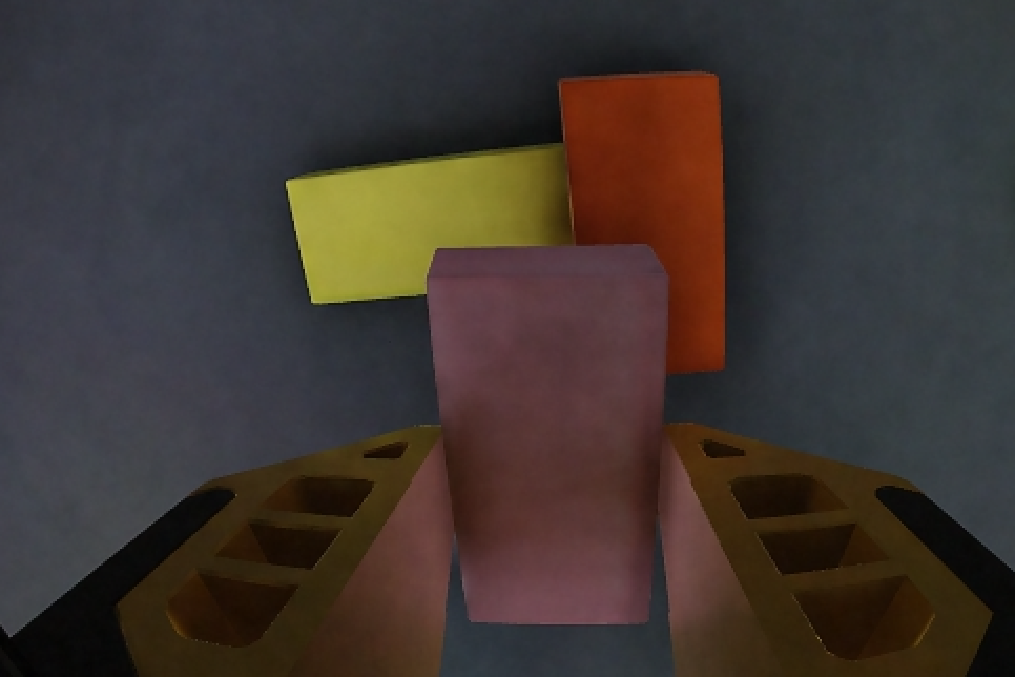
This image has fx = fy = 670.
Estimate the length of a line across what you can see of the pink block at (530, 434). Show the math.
Actual span ≈ 3.0 cm
Opposite edges: (441, 434), (661, 434)
Apparent span = 661 − 441 = 220 px
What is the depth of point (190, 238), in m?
0.156
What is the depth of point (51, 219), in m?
0.155
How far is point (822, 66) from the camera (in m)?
0.140
